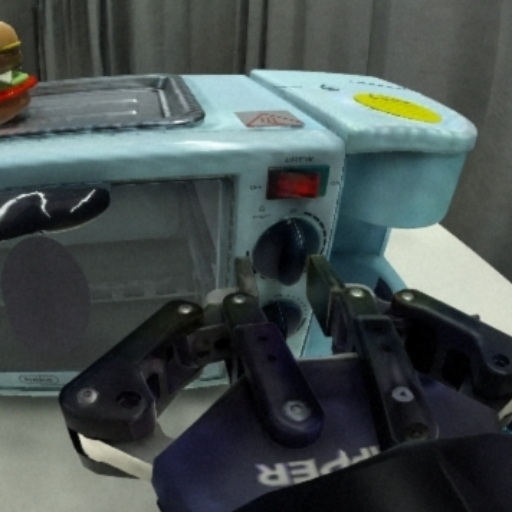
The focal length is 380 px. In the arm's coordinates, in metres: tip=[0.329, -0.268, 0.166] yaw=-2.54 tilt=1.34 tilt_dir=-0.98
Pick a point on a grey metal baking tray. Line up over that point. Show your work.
Grey metal baking tray: pixel (108, 108)
Going straight down, the gripper lands at: (248, 424)
Error right in the image ≈ -0.099 m
Error up in the image ≈ 0.102 m
Image right, in the arm's axes = (cos(yaw), sin(yaw)) = (cos(-2.54), sin(-2.54)) = (-0.824, -0.566)
Image up, in the arm's axes = (-sin(yaw), cos(yaw)) = (0.566, -0.824)
Move = error right × image right + error up × image up = -0.099 × (-0.824, -0.566) + 0.102 × (0.566, -0.824) = (0.139, -0.028) m
New position = tip + move = (0.329, -0.268) + (0.139, -0.028) = (0.468, -0.296) m
Length of the move = √(0.139² + (-0.028)²) = 0.142 m
Already lined up (within 0.02 m)? 0.142 ≥ 0.02, so no
